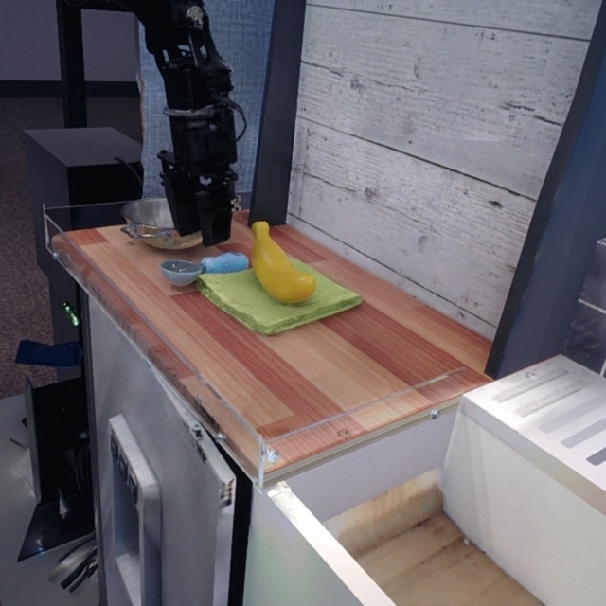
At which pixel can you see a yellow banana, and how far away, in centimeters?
[287, 280], 49.3 centimeters

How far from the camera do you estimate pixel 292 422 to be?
38.2 centimetres

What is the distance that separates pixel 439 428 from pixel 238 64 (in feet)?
1.567

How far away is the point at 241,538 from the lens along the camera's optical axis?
67.7 centimetres

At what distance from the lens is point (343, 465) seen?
381mm

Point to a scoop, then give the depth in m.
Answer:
[182,269], 0.546 m

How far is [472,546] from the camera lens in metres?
0.442

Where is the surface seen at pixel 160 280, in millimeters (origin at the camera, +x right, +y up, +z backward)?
(-123, 19, -543)

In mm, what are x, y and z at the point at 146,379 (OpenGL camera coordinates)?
(-113, -55, -452)

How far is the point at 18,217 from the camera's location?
82.32 inches

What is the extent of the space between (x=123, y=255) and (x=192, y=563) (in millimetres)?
290

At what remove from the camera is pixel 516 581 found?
41.9cm

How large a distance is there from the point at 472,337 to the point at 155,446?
0.259 metres

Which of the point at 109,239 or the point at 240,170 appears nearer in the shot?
the point at 109,239

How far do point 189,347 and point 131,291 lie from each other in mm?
102

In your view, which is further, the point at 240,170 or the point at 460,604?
the point at 240,170

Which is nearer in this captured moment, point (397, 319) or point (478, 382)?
point (478, 382)

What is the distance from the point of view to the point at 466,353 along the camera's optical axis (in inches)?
18.91

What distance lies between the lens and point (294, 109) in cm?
64.9
